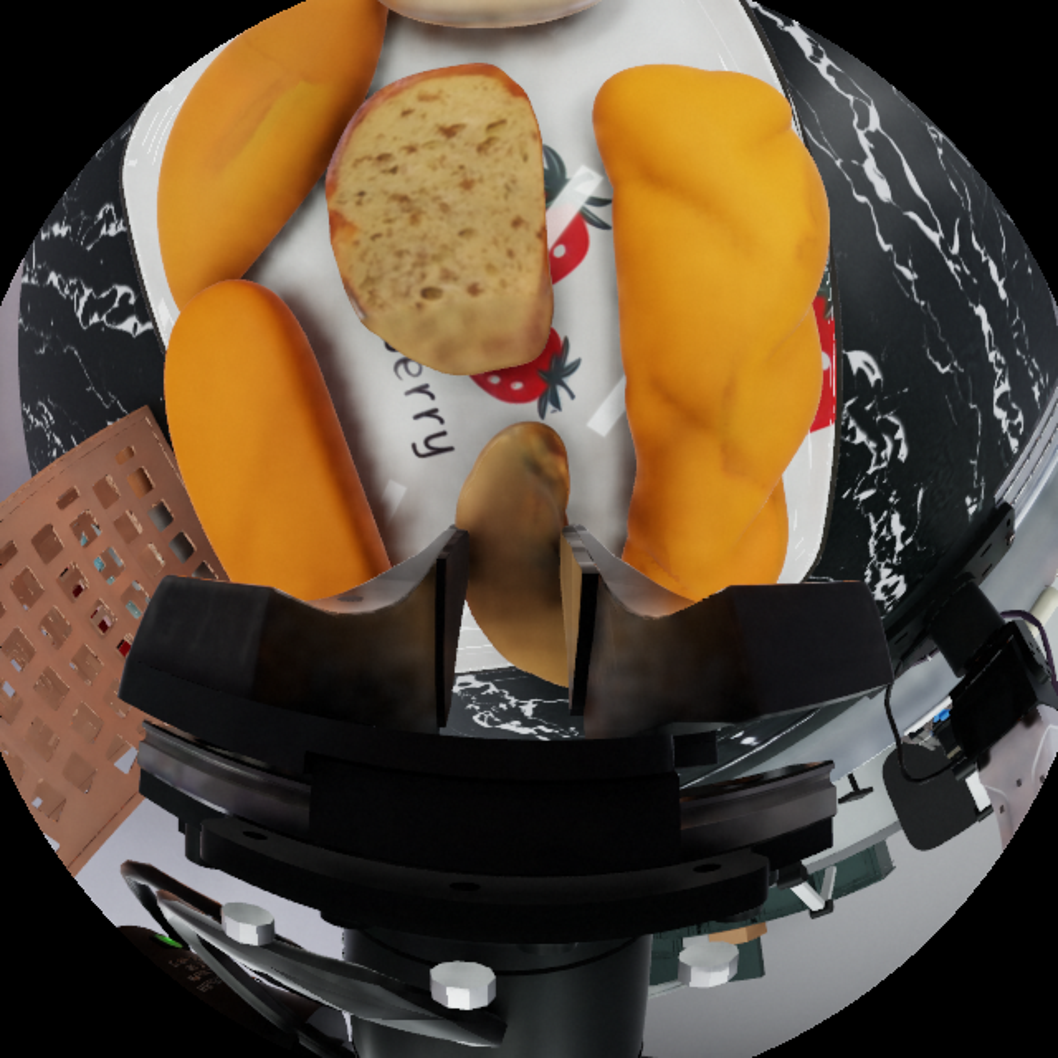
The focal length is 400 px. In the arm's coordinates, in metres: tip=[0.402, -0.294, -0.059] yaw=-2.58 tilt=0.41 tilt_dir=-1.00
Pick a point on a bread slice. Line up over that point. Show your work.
Bread slice: at (462, 219)
Spot straight below the gripper: (518, 490)
Gap right in the picture: about -0.015 m
Gap up in the picture: about 0.099 m
Picture right, in the arm's axes = (cos(yaw), sin(yaw)) = (cos(-2.58), sin(-2.58)) = (-0.846, -0.533)
Picture up, in the arm's axes = (-sin(yaw), cos(yaw)) = (0.533, -0.846)
Move = gap right * picture right + gap up * picture up = -0.015 * (-0.846, -0.533) + 0.099 * (0.533, -0.846) = (0.065, -0.076) m
Goal = tip + move = (0.402, -0.294) + (0.065, -0.076) = (0.467, -0.370) m
Distance to move = sqrt(0.065^2 + (-0.076)^2) = 0.100 m
Lined up before moving (within 0.02 m)? 0.100 >= 0.02, so no
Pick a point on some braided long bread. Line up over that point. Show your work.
Braided long bread: at (678, 247)
Spot straight below the gripper: (518, 490)
Gap right in the picture: about 0.044 m
Gap up in the picture: about 0.090 m
Picture right, in the arm's axes = (cos(yaw), sin(yaw)) = (cos(-2.58), sin(-2.58)) = (-0.846, -0.533)
Picture up, in the arm's axes = (-sin(yaw), cos(yaw)) = (0.533, -0.846)
Move = gap right * picture right + gap up * picture up = 0.044 * (-0.846, -0.533) + 0.090 * (0.533, -0.846) = (0.011, -0.100) m
Goal = tip + move = (0.402, -0.294) + (0.011, -0.100) = (0.413, -0.394) m
Distance to move = sqrt(0.011^2 + (-0.100)^2) = 0.101 m
Lined up before moving (within 0.02 m)? 0.101 >= 0.02, so no
